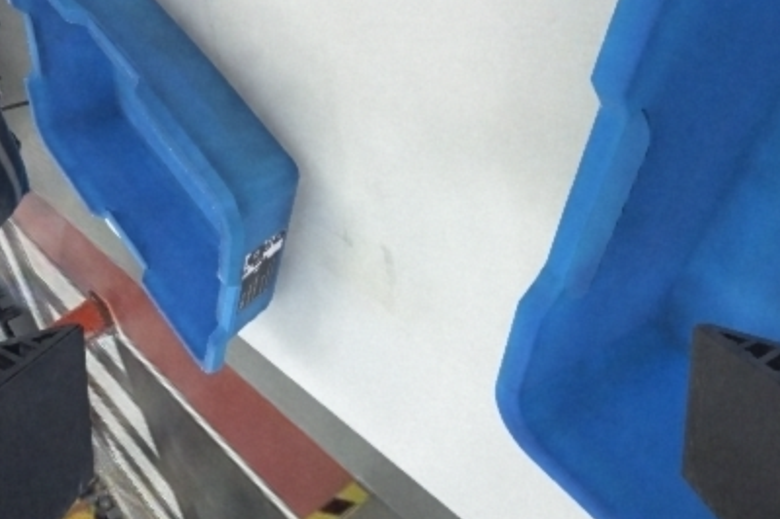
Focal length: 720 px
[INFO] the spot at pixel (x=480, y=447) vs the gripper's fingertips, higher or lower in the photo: lower
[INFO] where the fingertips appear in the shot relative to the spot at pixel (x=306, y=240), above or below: below
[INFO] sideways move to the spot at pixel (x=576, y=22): right 3.1 inches
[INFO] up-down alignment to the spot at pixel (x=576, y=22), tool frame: up 3.0 inches
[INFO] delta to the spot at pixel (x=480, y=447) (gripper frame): right 2.8 inches; down 7.1 inches; forward 12.3 inches
